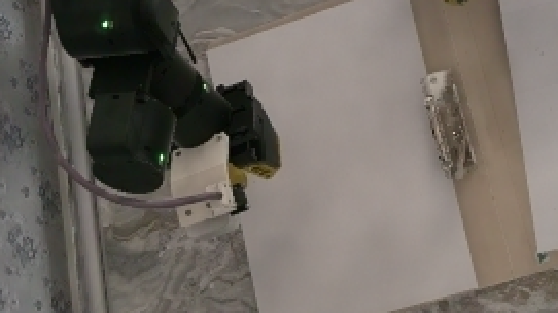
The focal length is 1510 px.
**How far does the camera sit from point x=58, y=19?**
From where the picture was taken, point x=58, y=19 is about 1.16 m away.

**Could you work out the distance between point x=54, y=225 and the brown rectangular board at x=499, y=229?**
Measured point to point, point x=54, y=225 and the brown rectangular board at x=499, y=229 are 0.48 m apart.

**Work out how far the brown rectangular board at x=499, y=229 is from the camera's viewpoint.**
The z-distance from the camera to the brown rectangular board at x=499, y=229 is 1.34 m.

